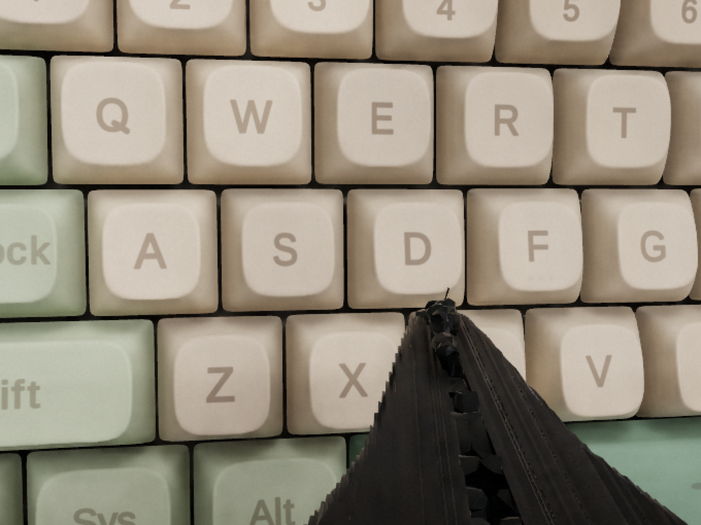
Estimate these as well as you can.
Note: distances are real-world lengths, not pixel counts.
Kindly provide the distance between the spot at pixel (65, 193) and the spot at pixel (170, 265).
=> 19 millimeters
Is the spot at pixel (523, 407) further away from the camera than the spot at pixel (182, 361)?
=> Nope
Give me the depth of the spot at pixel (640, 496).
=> 59 millimeters
